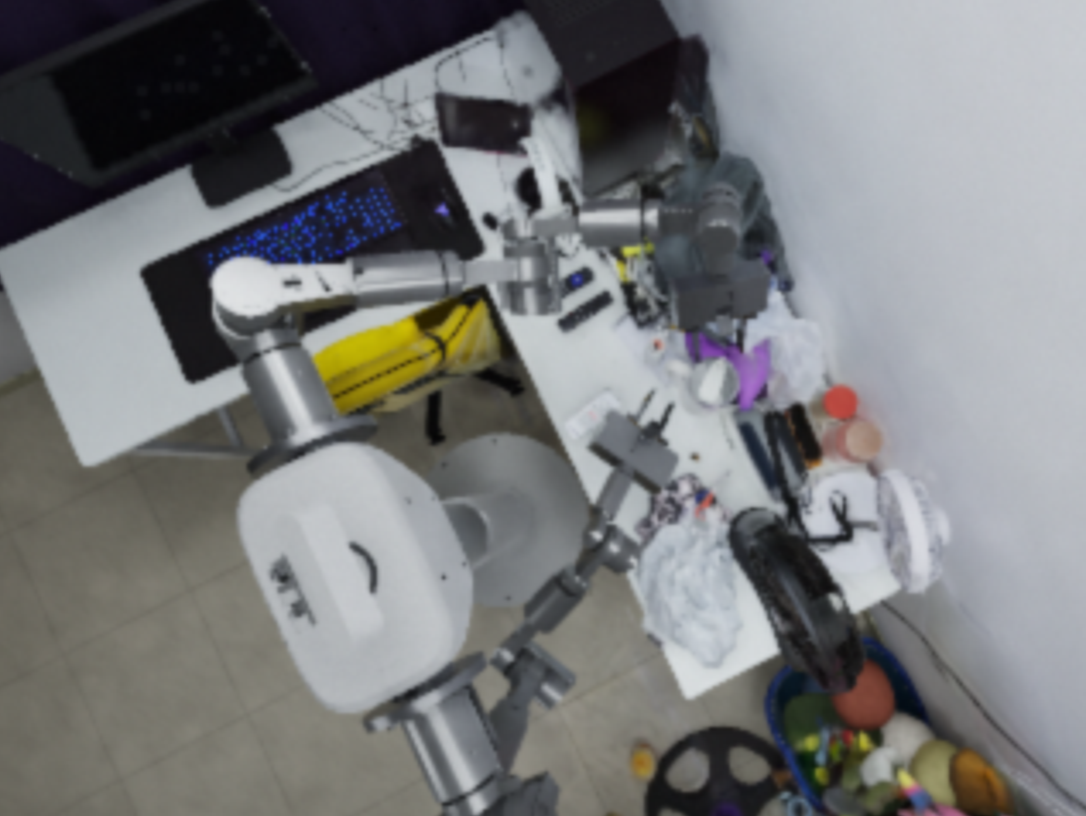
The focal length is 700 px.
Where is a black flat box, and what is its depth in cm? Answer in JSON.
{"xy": [505, 125], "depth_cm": 158.2}
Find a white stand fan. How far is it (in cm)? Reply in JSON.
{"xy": [878, 502], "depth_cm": 135.3}
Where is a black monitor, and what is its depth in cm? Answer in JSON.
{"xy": [63, 97], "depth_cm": 124.5}
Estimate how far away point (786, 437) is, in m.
1.519
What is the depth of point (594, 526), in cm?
123.3
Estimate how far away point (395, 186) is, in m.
1.635
